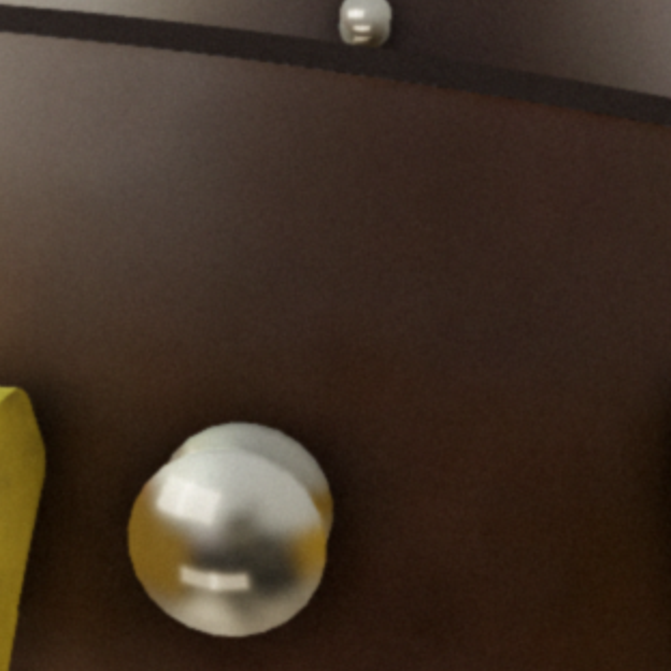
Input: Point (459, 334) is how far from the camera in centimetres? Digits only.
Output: 10.2
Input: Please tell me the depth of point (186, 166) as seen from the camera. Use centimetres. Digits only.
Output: 10.2
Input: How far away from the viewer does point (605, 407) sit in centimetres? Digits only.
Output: 10.2
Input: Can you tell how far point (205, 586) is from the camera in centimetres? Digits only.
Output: 8.3
